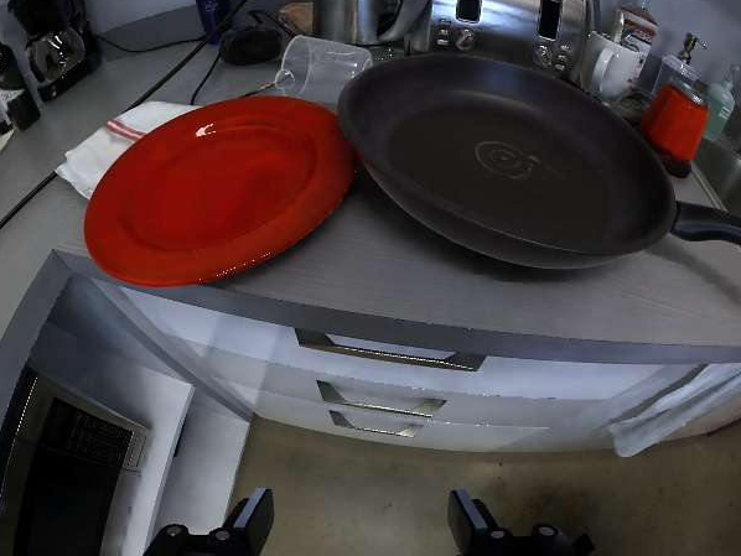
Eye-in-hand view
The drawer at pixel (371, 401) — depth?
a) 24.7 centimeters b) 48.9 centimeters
b
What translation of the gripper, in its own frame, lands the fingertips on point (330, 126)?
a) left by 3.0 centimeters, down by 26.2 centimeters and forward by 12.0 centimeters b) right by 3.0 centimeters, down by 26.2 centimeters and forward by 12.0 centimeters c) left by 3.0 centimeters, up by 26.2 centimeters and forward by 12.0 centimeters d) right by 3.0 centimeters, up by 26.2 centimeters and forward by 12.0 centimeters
c
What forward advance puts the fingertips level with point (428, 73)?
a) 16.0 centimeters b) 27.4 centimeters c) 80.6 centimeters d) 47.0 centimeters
a
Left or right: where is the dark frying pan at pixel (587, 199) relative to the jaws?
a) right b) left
a
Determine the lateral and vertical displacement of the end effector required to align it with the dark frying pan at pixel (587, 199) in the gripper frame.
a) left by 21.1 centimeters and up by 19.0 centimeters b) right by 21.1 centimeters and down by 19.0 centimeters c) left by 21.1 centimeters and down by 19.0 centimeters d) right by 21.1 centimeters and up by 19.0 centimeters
d
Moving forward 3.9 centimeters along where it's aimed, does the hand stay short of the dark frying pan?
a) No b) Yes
b
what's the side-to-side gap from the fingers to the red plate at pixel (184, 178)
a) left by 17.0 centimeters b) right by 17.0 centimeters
a
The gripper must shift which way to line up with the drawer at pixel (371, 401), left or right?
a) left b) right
b
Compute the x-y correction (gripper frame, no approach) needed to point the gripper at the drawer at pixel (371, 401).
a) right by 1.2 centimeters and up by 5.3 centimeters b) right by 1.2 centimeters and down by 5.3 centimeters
b
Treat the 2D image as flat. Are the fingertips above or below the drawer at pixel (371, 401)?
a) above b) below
b
